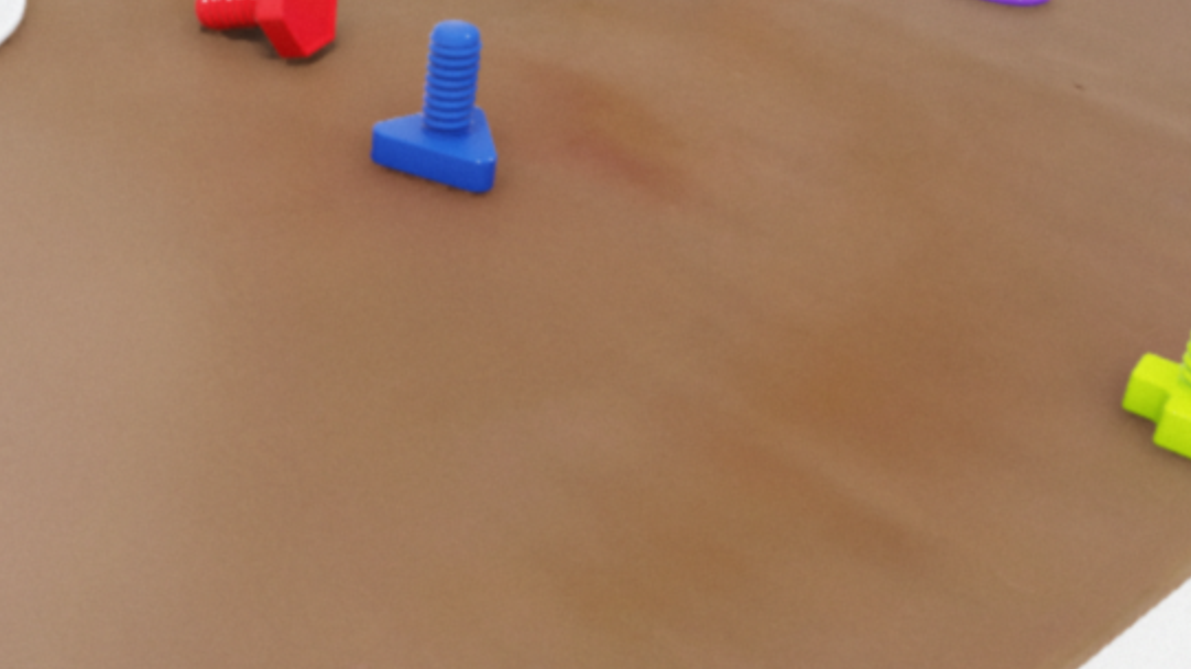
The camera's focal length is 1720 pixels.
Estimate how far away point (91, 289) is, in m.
0.566
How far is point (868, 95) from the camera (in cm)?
76.2
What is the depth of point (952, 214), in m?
0.662
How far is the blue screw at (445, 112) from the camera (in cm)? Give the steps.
True size ≈ 6.1 cm
Edge pixels: (426, 177), (472, 24)
Apparent size = sqrt((472 - 426)^2 + (177 - 24)^2) = 160 px
Distance = focal length * true size / apparent size = 1720 * 6.1 / 160 = 65.6 cm
